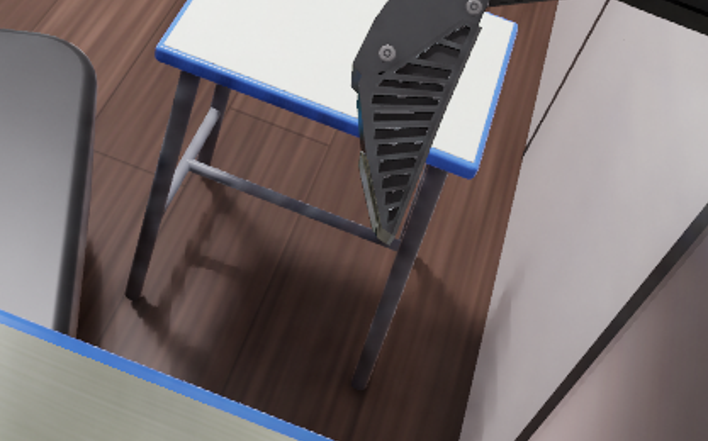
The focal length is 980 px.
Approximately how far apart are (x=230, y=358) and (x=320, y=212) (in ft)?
0.727

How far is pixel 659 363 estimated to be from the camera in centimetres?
67.6

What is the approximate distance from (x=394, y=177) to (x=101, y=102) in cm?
127.7

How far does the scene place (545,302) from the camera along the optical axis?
107.5cm

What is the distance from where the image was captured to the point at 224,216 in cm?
139.8

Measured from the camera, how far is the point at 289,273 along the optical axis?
136.2cm

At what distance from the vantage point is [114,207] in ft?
4.456

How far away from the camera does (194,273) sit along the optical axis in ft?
4.338

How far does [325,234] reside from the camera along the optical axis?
4.665 ft

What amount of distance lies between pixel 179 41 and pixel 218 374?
461mm

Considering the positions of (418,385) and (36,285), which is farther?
(418,385)

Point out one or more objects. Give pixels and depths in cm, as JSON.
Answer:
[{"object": "stool", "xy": [316, 14], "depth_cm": 104.3}]

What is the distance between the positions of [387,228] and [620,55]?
97.6 cm

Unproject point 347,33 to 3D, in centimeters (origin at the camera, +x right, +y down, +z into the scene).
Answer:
(-0.8, -19.8, 103.6)

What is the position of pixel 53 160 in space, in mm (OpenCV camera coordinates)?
(-308, -62, 986)

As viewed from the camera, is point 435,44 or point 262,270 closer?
point 435,44

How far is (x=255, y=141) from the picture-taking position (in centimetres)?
150.4

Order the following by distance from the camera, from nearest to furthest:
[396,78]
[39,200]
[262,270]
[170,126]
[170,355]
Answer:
[396,78], [39,200], [170,126], [170,355], [262,270]
